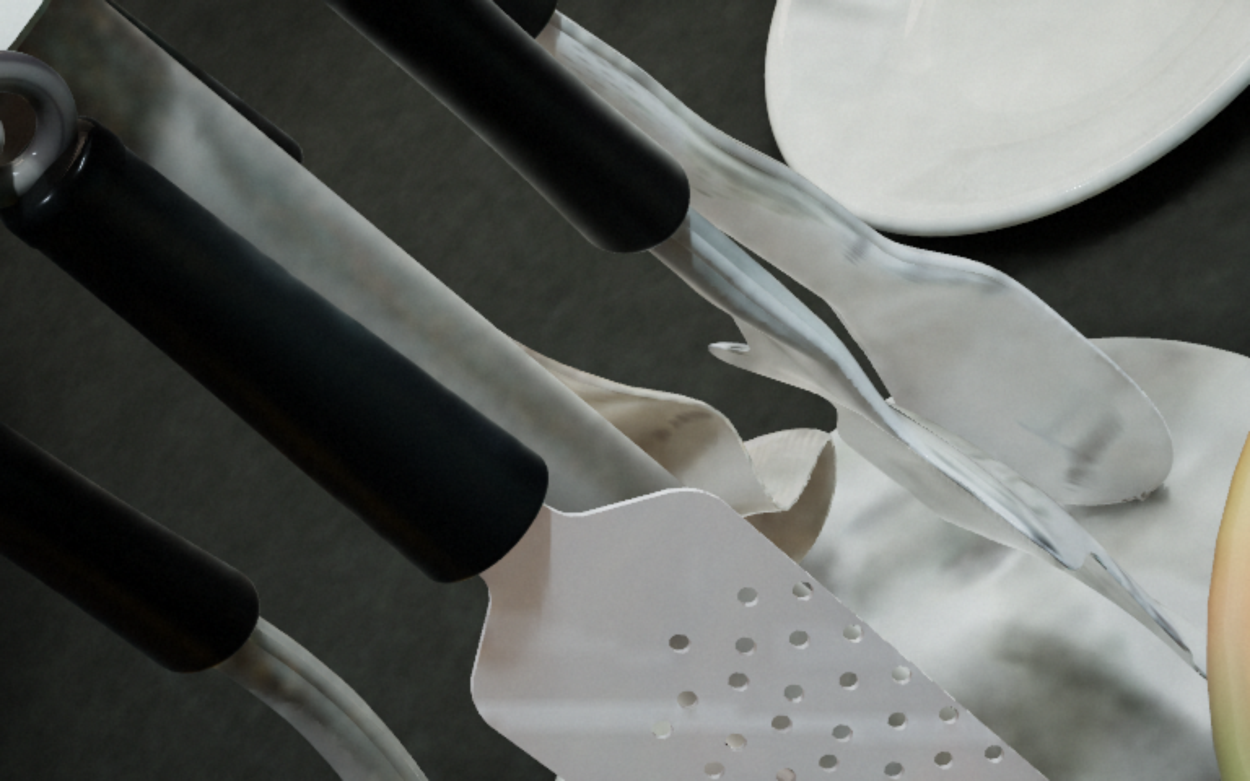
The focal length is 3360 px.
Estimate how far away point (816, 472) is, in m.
0.433
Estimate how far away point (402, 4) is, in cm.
29.7
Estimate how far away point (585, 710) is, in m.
0.332
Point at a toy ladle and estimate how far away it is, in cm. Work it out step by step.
Position in the image: (217, 632)
Edges: (170, 670), (234, 567)
Apparent span = √((234 − 170)² + (670 − 567)²) = 121 px
Actual span ≈ 1.2 cm
Distance = focal length × actual span ÷ apparent span = 3360 × 1.2 ÷ 121 = 33.3 cm
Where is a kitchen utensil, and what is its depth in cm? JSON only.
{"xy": [539, 685], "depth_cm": 32.8}
